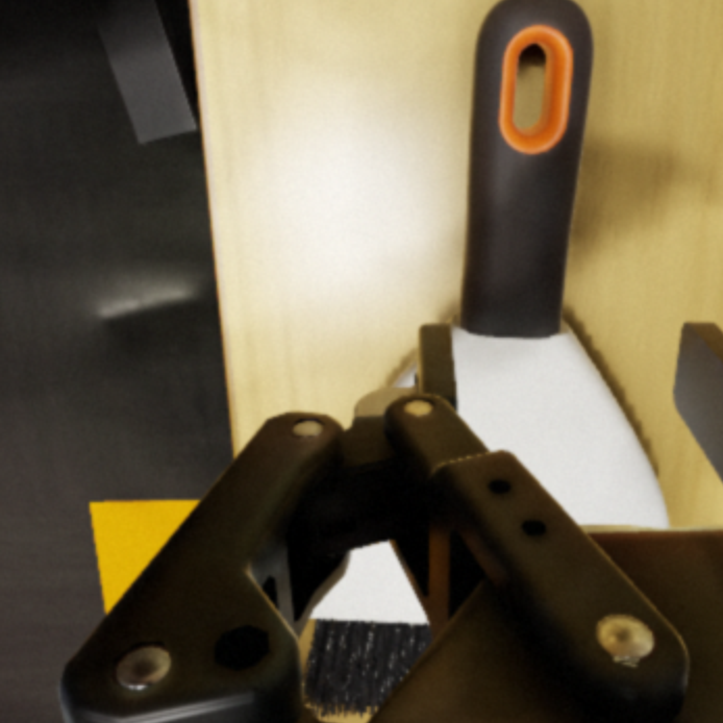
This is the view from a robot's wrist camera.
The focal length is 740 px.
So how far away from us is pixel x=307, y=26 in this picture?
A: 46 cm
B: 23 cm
B
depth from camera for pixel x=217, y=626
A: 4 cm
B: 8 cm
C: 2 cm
B
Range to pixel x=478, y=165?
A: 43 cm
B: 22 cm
B
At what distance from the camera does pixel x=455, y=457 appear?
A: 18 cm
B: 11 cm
B
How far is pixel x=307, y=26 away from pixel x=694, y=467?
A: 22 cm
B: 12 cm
A
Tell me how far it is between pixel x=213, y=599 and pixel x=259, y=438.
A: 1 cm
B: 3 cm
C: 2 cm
B
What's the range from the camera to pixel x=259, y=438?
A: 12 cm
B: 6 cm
A
